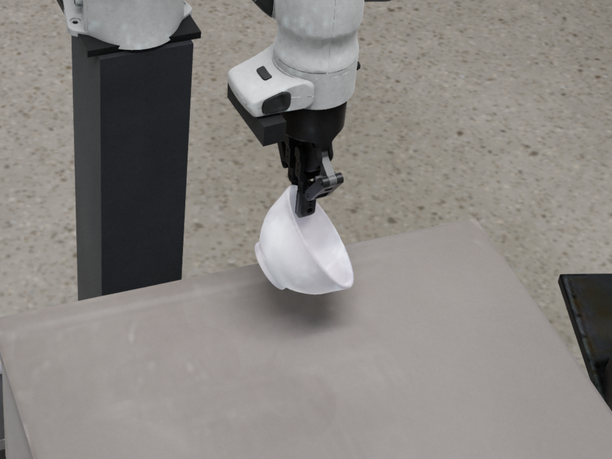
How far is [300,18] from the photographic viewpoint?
1.271m

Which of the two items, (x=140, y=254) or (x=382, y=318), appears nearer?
(x=382, y=318)

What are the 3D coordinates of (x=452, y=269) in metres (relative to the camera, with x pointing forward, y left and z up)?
(1.582, -0.177, -0.049)

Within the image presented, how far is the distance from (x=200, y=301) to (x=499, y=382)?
351mm

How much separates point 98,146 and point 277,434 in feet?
2.378

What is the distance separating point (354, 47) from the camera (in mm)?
1322

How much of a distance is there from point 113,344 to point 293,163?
28.2cm

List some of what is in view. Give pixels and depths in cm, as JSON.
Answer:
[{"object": "white bowl", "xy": [319, 248], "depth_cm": 149.9}]

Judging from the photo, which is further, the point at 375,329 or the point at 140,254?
the point at 140,254

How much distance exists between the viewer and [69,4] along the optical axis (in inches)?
74.63

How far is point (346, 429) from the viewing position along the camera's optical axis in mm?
1385

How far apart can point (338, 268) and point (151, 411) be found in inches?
10.62

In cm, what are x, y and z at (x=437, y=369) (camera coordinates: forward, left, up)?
(146.1, -14.7, -15.6)

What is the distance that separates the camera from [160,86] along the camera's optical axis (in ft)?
6.257

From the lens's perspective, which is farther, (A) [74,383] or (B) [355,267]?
(B) [355,267]

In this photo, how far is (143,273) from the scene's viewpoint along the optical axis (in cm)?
215.5

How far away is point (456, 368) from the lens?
146.5 cm

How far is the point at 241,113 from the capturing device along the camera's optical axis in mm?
1365
